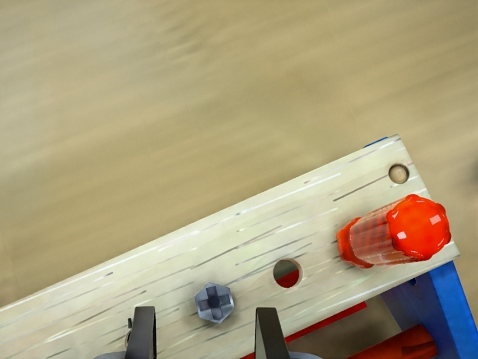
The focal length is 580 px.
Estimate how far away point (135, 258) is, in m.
0.289
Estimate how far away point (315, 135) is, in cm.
42.6
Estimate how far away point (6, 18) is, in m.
0.441
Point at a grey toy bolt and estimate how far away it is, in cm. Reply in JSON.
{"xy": [214, 307], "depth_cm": 28.3}
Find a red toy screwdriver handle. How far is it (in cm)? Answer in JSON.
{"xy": [414, 225], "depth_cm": 21.3}
